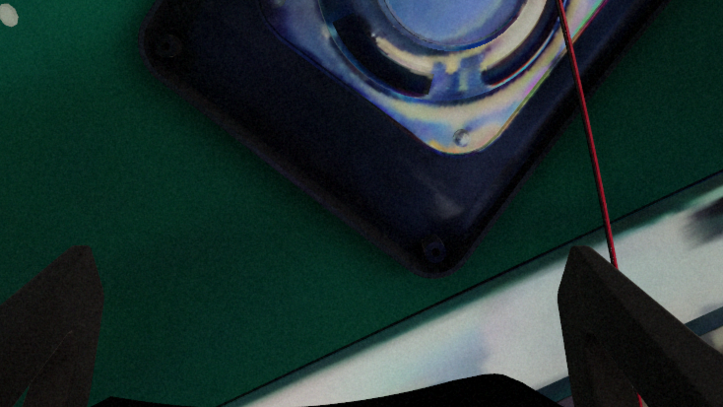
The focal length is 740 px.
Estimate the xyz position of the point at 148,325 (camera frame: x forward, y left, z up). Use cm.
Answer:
(29.7, 8.6, -4.9)

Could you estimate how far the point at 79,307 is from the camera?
121 mm

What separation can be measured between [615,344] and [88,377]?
8.6 centimetres

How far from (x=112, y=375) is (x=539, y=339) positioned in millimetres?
175

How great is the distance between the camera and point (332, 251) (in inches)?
11.52

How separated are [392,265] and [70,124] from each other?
0.136m

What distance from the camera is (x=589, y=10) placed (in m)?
0.250

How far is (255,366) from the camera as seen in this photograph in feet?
0.995

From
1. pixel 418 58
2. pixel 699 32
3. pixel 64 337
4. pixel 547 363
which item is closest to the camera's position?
pixel 64 337

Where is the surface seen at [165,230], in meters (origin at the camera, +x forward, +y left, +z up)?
(0.287, 0.077, -0.010)

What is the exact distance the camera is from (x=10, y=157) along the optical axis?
278mm

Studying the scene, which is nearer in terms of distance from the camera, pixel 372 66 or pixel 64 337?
pixel 64 337

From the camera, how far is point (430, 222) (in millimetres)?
279

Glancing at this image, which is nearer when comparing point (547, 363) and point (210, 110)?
point (210, 110)

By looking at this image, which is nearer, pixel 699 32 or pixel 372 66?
pixel 372 66

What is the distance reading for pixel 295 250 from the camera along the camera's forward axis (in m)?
0.292

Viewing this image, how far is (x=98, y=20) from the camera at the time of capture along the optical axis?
10.50 inches

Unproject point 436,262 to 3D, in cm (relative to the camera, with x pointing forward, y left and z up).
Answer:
(27.5, -2.8, -2.2)

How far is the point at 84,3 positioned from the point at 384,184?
130 mm

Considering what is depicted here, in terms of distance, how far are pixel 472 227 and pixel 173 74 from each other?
4.86 inches

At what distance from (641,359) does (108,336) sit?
0.242m

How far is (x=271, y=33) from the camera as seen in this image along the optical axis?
248 millimetres

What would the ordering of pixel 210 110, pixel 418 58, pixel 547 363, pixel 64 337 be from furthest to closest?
1. pixel 547 363
2. pixel 210 110
3. pixel 418 58
4. pixel 64 337
